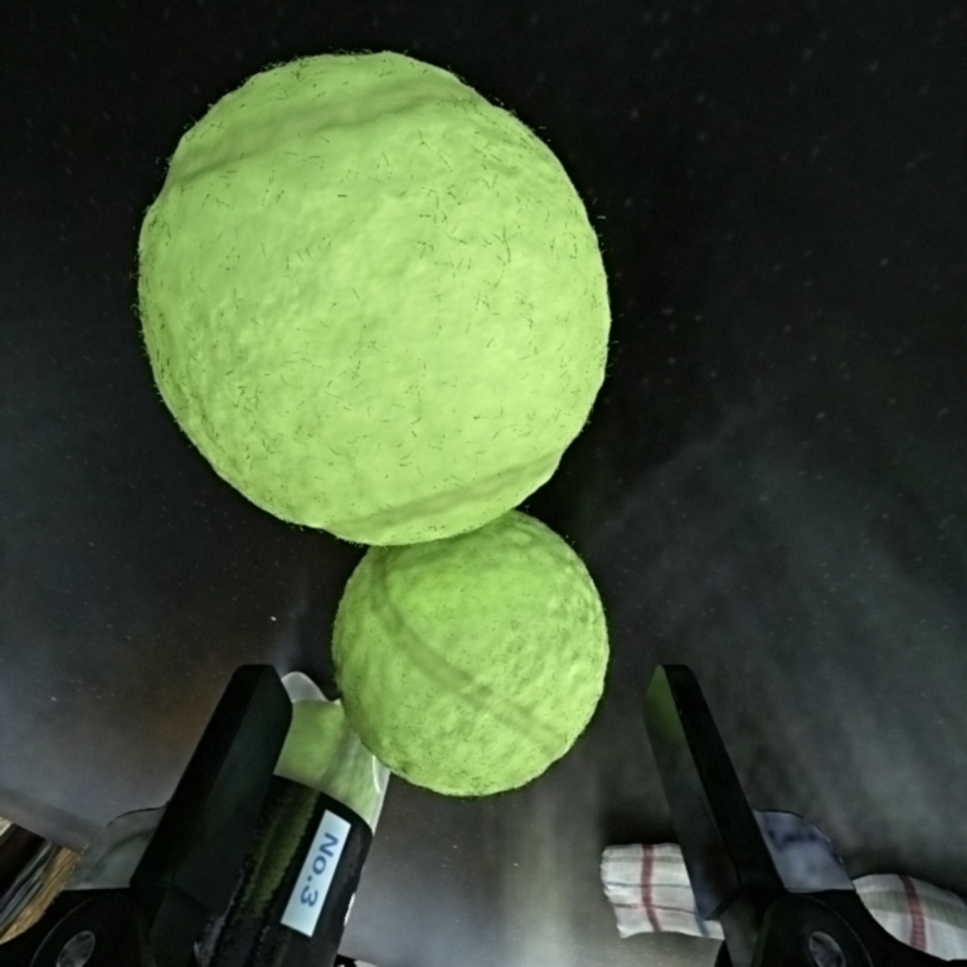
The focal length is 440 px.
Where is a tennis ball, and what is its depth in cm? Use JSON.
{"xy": [470, 617], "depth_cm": 8.2}
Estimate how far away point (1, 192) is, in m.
0.106
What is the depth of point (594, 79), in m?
0.076
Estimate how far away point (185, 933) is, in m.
0.070
